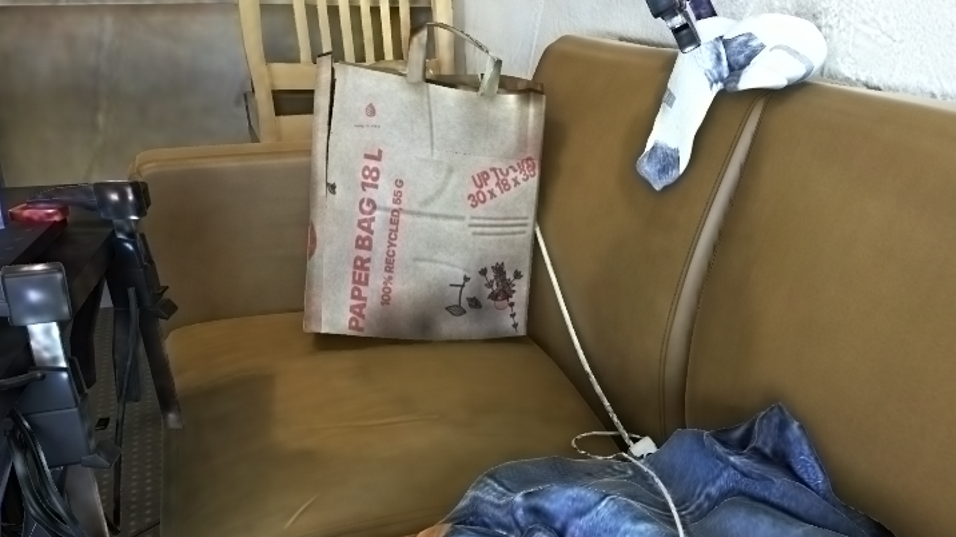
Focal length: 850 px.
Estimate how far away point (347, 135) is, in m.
1.070
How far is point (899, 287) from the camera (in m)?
0.658
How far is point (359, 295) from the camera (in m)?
1.111
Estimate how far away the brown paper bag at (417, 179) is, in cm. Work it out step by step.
Actual size ≈ 29.8 cm
Edges: (311, 174), (539, 186)
Size in pixels = sqrt((539 - 311)^2 + (186 - 174)^2) = 228 px
Distance = focal length * actual size / size in pixels = 850 * 29.8 / 228 = 111.1 cm
